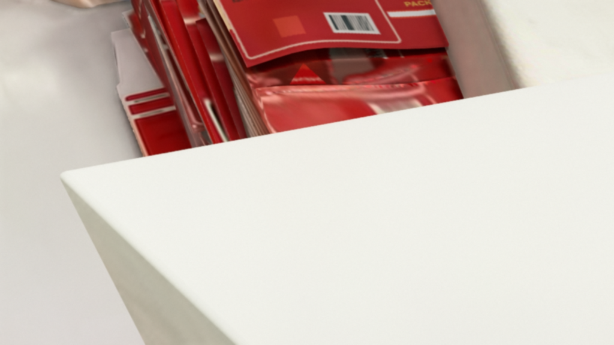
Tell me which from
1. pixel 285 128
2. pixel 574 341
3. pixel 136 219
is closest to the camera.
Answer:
pixel 574 341

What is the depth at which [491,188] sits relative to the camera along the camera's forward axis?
0.347 m

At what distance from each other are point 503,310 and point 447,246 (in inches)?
0.94

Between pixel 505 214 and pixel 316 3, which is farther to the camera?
pixel 316 3

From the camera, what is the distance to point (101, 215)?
34.2 cm

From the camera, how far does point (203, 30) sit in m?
0.645

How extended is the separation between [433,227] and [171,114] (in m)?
0.455

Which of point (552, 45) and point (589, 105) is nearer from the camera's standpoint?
point (589, 105)

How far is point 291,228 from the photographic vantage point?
1.109 ft

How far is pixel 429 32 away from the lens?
2.034ft

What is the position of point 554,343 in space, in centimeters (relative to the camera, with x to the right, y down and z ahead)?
(6.3, 4.4, 31.7)

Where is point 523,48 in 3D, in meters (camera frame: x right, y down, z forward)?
(0.093, -0.053, 0.537)

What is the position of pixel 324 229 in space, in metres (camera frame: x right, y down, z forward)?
(0.005, 0.015, 0.338)

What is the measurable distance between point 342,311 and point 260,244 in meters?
0.030

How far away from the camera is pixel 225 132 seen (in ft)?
2.067

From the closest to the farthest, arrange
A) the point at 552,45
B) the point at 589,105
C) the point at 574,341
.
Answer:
1. the point at 574,341
2. the point at 589,105
3. the point at 552,45

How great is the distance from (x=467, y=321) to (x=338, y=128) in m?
0.071

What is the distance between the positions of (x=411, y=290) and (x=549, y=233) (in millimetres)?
43

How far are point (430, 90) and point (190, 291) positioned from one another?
0.305 meters

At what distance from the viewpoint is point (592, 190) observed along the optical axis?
346 mm

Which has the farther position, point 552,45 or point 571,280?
point 552,45

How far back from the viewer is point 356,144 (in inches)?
13.99

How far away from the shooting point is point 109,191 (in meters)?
0.345
